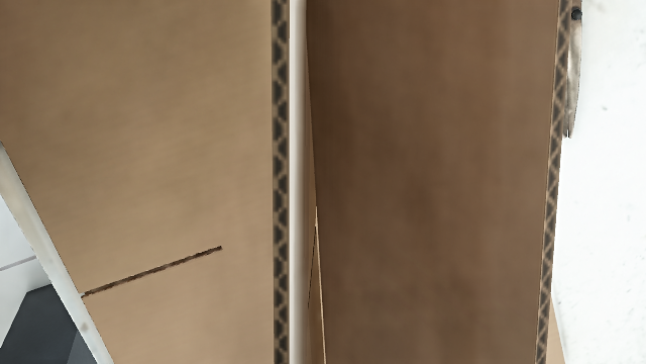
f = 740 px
Using depth, how far is pixel (278,117) from pixel (69,79) in cm?
about 40.8 centimeters
Pixel (404,146) and pixel (278,117): which one is nearer to the camera?
pixel (278,117)
What depth would a depth sensor at the camera report for pixel (69,79) in cm?
about 49.5 centimeters
Find the depth of pixel (451,334). [cm]
about 18.7 centimeters
